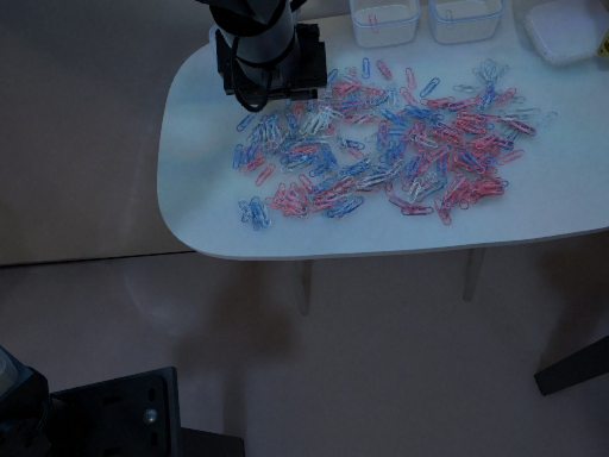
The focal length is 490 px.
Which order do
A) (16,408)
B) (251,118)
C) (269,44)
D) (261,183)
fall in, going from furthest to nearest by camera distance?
(251,118) → (261,183) → (269,44) → (16,408)

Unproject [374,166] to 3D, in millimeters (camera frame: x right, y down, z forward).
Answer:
(71, -64, 501)

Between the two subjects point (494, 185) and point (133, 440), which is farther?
point (494, 185)

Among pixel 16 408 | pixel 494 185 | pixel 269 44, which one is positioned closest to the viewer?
pixel 16 408

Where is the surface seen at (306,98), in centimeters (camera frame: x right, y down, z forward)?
(0.2, -12.6, 47.4)

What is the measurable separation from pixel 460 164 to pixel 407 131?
0.215ft

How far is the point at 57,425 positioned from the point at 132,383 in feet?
0.208

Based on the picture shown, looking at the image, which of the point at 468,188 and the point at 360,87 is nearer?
the point at 468,188

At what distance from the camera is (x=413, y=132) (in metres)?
0.510

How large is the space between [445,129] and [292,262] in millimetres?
465

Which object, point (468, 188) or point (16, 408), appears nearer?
point (16, 408)

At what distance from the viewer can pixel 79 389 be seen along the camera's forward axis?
41.9 cm

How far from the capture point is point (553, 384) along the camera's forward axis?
2.815 feet

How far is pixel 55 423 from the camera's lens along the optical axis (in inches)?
14.52

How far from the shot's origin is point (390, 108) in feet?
1.731

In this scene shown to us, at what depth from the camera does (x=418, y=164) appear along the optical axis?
489 millimetres

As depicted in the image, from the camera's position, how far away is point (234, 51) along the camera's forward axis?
0.351 metres

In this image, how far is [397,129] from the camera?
519 mm

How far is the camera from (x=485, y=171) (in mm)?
480

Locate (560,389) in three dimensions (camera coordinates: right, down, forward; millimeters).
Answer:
(436, 274, 833)

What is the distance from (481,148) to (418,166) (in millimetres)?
65

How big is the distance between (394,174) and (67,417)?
0.360 meters

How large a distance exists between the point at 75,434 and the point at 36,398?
98mm
